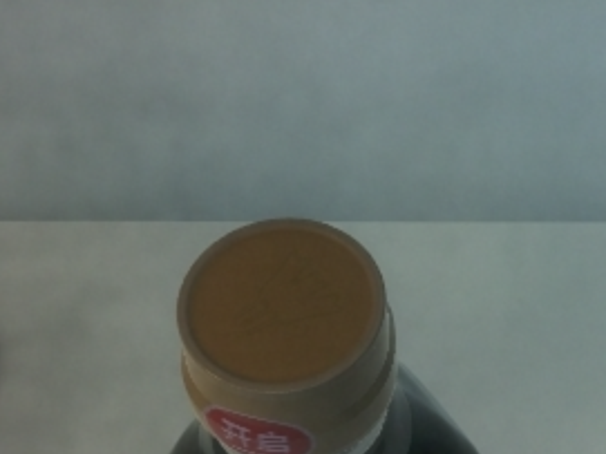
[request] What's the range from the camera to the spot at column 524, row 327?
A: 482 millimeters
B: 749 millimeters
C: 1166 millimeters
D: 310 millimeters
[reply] A
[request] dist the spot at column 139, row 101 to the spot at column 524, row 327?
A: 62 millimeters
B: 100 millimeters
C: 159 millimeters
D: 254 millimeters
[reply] C
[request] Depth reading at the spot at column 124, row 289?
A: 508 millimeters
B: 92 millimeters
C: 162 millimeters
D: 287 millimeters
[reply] A
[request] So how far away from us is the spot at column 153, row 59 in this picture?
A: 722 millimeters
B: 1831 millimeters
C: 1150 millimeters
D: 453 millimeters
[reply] D
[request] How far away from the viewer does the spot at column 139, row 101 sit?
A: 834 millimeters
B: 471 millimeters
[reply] B
